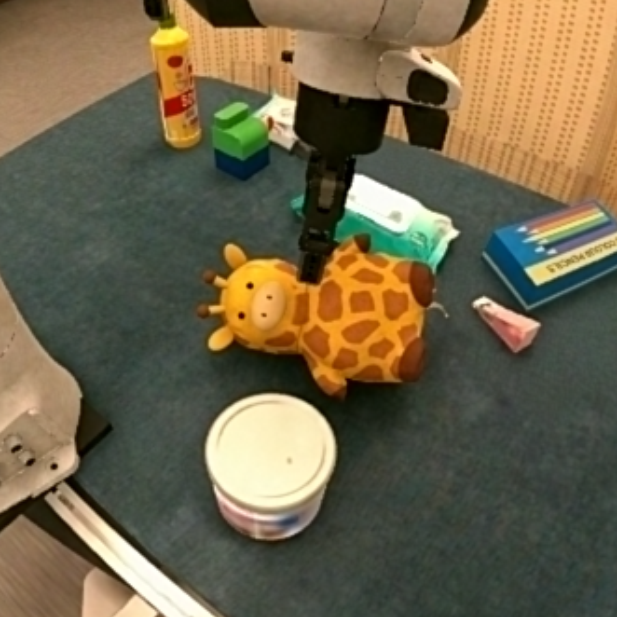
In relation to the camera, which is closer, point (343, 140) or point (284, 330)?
point (343, 140)

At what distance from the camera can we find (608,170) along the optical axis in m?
1.143

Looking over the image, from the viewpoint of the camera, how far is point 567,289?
0.588 metres

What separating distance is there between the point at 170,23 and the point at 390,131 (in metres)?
0.946

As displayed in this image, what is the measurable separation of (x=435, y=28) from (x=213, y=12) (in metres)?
0.116

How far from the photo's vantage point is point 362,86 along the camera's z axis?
32.3 cm

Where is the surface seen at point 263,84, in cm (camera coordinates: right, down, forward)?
(-11.6, -63.9, 133.6)

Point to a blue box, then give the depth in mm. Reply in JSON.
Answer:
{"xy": [548, 271], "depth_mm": 556}

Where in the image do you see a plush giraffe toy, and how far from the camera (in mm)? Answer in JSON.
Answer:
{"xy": [384, 330], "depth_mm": 449}

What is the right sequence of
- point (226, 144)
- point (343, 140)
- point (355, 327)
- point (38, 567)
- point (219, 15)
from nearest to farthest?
point (219, 15) → point (343, 140) → point (355, 327) → point (226, 144) → point (38, 567)

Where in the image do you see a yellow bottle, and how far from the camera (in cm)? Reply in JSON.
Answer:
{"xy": [179, 120], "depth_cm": 74.4}

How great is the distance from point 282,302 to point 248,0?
0.283 metres

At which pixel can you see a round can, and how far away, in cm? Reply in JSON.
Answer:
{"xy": [278, 524], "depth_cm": 36.8}

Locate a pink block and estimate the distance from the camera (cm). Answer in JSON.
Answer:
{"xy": [521, 332], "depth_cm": 52.2}

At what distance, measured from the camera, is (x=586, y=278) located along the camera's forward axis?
1.943 ft

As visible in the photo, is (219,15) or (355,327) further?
(355,327)

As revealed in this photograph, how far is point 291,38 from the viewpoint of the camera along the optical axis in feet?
3.926

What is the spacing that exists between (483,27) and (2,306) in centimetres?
129.5

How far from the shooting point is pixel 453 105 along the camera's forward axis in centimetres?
33.3

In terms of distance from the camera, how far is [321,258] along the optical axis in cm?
39.9

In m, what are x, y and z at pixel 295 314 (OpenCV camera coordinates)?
(-0.012, 0.005, 0.466)

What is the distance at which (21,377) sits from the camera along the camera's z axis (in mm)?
363
